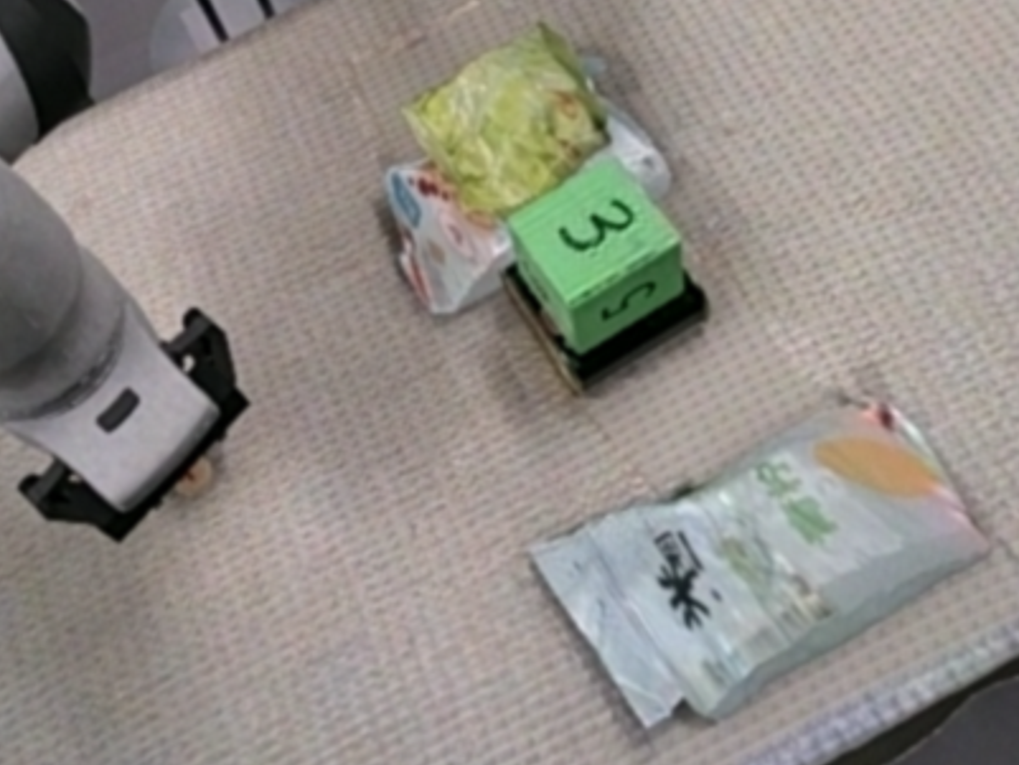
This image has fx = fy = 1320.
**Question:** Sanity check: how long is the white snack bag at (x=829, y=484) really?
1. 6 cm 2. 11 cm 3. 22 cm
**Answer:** 3

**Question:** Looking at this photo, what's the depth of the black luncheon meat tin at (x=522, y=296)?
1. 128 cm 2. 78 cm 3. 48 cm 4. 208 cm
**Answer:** 2

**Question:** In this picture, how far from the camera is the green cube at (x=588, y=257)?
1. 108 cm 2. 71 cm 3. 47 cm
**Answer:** 2

